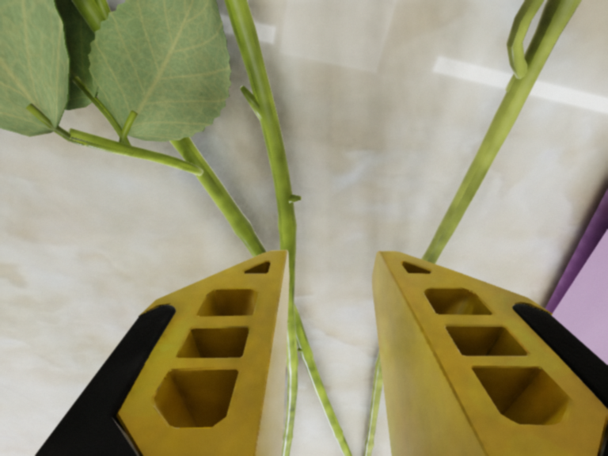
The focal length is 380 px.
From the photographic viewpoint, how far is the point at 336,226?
138 mm

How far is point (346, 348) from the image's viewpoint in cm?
18.0

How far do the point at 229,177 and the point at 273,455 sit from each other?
8.4cm

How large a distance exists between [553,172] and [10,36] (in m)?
0.15

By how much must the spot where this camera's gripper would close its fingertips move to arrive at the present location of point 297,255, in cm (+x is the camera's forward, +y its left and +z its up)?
(4.2, 1.0, -0.1)

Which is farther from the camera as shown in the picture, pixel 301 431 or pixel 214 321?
pixel 301 431

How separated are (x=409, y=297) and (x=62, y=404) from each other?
0.683ft

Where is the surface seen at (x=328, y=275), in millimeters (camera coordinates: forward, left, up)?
(152, -10, -19)

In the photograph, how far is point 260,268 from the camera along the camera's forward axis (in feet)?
0.29

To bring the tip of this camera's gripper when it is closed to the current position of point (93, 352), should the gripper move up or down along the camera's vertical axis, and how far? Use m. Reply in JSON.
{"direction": "down", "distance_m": 0.048}

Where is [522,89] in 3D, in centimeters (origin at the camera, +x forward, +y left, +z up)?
(7.9, -4.5, 2.9)

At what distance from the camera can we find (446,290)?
0.260 feet

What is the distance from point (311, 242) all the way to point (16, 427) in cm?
20.4

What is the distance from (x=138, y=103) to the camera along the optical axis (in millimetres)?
85

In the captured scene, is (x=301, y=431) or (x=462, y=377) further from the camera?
(x=301, y=431)

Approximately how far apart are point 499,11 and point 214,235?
0.11 metres

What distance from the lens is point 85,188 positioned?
12.6 centimetres

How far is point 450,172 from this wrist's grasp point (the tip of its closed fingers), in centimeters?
5.6

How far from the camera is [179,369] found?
0.187 feet

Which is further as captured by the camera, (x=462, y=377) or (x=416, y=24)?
(x=416, y=24)

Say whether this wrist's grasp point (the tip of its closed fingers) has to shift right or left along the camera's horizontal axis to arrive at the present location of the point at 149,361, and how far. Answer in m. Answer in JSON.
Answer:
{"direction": "left", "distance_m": 0.032}

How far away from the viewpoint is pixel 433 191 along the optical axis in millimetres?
131

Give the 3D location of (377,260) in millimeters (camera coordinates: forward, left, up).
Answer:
(99, -19, -8)

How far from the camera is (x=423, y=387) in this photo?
0.213 ft

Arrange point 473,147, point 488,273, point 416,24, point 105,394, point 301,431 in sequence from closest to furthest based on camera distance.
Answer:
point 105,394, point 416,24, point 473,147, point 488,273, point 301,431

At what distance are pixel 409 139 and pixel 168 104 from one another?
0.239 ft

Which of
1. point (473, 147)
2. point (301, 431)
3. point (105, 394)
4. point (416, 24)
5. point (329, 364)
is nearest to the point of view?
point (105, 394)
